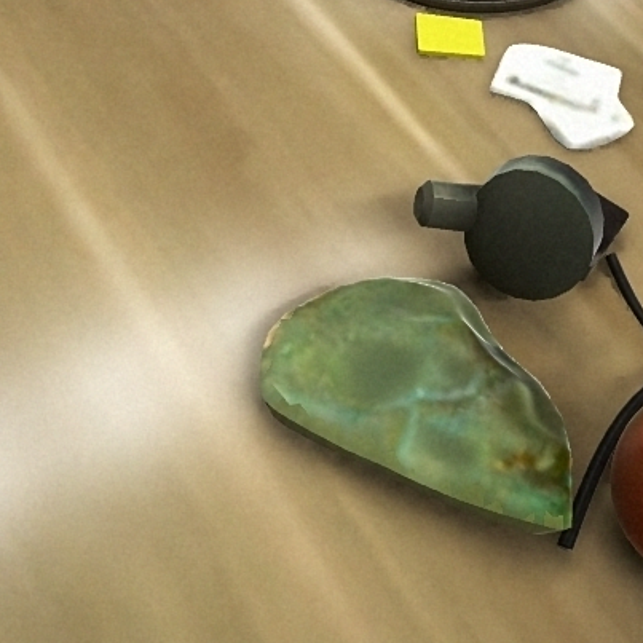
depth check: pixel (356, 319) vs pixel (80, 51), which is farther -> pixel (80, 51)
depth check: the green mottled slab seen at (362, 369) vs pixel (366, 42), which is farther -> pixel (366, 42)
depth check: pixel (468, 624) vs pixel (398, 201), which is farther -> pixel (398, 201)
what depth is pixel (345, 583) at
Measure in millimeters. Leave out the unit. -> 277
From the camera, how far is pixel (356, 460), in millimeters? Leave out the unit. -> 299
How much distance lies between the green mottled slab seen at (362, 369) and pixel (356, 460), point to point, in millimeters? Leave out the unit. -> 32
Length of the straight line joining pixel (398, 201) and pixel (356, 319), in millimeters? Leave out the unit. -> 94
